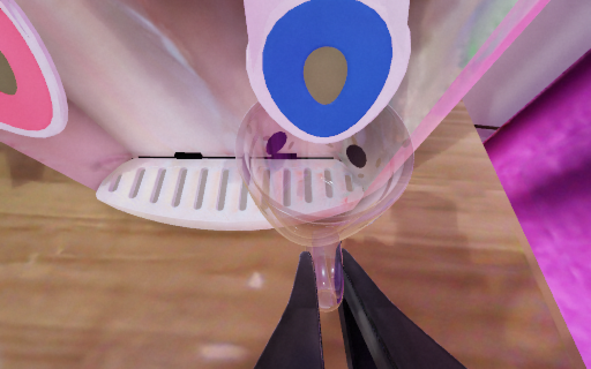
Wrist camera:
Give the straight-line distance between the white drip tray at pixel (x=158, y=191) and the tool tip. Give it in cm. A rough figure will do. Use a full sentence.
The white drip tray is located 15 cm from the end effector's fingertips.

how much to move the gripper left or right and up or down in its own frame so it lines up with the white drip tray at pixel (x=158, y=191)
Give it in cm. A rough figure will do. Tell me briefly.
The gripper should go 12 cm left and 2 cm down.

